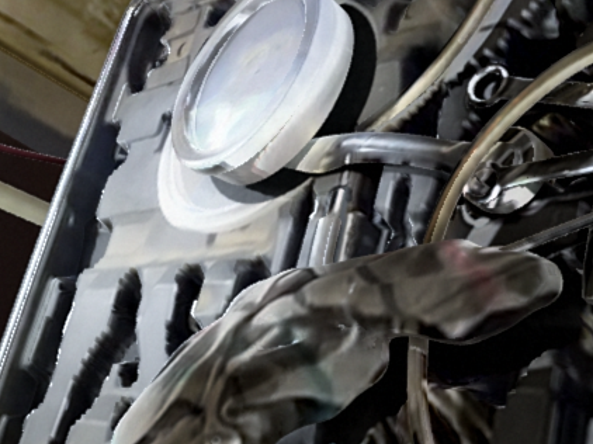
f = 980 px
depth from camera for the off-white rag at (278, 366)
33.7 centimetres
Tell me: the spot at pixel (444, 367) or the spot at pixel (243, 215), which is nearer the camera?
The spot at pixel (444, 367)
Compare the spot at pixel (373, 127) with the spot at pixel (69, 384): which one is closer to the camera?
The spot at pixel (373, 127)
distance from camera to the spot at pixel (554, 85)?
33.3 centimetres
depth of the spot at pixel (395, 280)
33.1 centimetres
